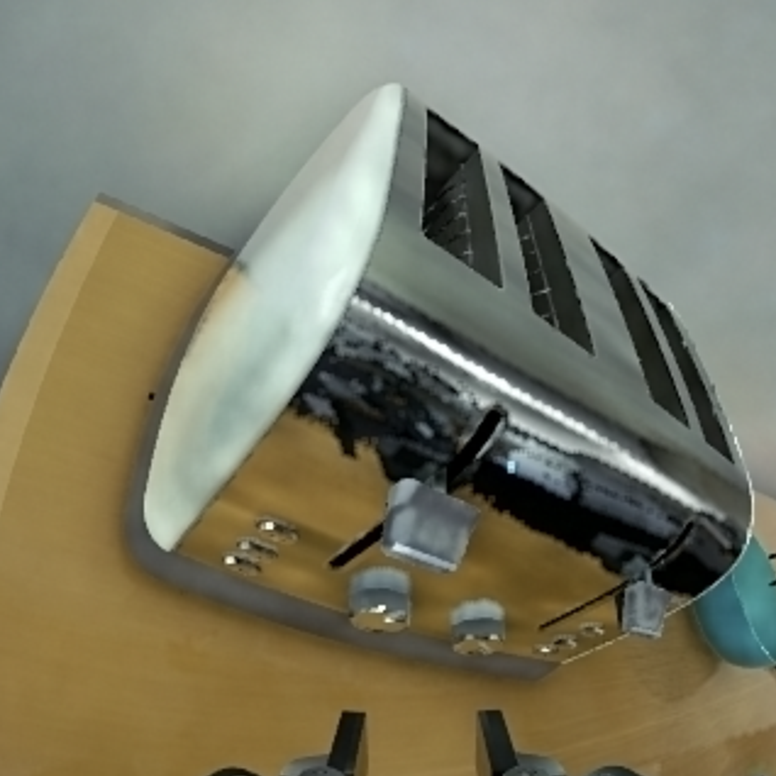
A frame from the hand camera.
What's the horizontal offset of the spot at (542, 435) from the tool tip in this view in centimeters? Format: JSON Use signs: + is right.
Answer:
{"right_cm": 3.9}
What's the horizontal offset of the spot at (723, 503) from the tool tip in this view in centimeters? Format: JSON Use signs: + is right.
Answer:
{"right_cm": 14.4}
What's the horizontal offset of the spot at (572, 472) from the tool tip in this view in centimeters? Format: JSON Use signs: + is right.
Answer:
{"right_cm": 5.2}
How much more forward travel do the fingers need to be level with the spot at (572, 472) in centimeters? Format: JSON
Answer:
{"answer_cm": 2.2}
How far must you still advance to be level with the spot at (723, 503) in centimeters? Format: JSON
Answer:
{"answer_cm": 7.1}
